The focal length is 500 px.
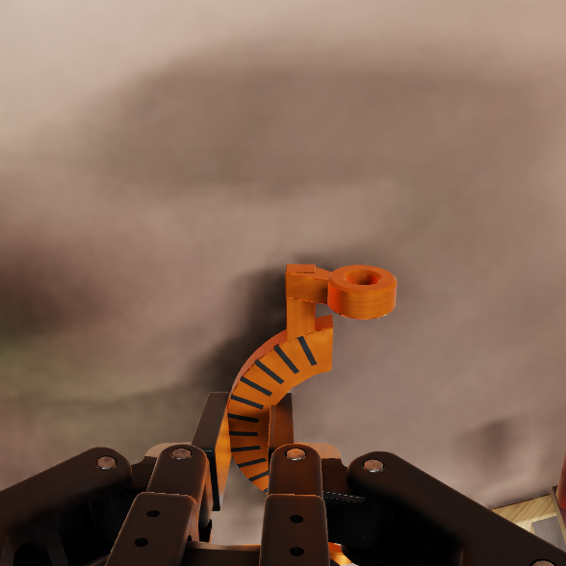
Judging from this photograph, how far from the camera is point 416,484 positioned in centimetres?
10.1

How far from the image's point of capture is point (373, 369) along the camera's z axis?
172mm

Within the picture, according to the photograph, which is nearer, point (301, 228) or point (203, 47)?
point (203, 47)

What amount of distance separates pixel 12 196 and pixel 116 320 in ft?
0.178

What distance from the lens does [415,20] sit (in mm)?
109

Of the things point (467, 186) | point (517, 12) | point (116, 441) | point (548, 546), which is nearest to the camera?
point (548, 546)

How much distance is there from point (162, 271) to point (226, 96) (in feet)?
0.191

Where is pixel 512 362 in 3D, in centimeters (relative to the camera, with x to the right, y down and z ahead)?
(8.4, 2.9, 16.9)

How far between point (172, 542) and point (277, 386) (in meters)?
0.072

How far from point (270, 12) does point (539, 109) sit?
0.075 metres

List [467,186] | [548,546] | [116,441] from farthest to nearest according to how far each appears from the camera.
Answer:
[116,441] → [467,186] → [548,546]

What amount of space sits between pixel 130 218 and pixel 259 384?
0.062m

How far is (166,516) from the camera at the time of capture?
0.278 feet

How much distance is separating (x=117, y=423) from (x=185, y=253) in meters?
0.090

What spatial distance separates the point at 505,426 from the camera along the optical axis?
189 mm

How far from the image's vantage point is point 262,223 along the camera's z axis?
0.142m

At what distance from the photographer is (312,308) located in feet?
0.444

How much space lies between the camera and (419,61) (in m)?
0.114

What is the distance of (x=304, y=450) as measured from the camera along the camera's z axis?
116 mm

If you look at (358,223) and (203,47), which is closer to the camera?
(203,47)

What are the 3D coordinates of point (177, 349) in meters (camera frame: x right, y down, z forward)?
(-0.036, 0.023, 0.170)

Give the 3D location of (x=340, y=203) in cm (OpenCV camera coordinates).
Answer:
(1.6, -2.2, 13.8)

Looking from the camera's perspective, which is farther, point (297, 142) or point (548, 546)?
point (297, 142)
